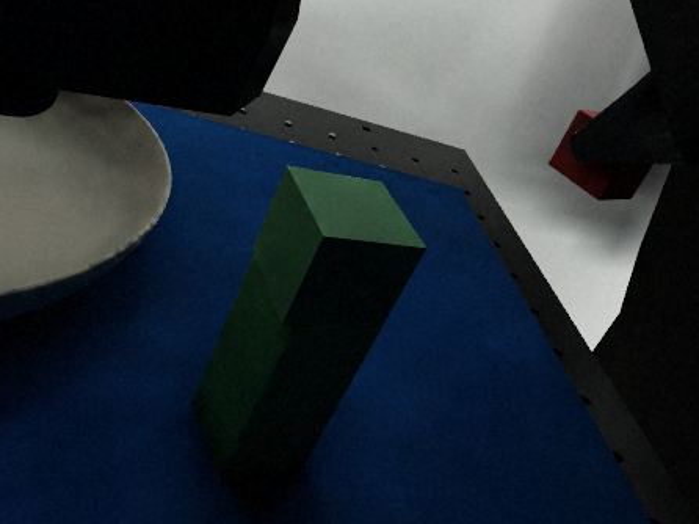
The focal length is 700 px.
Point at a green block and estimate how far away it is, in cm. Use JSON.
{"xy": [264, 408], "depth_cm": 18.4}
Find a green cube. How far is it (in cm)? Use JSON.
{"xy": [326, 265], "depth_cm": 16.1}
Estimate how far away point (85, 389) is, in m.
0.206
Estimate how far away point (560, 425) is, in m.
0.270
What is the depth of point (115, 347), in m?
0.224
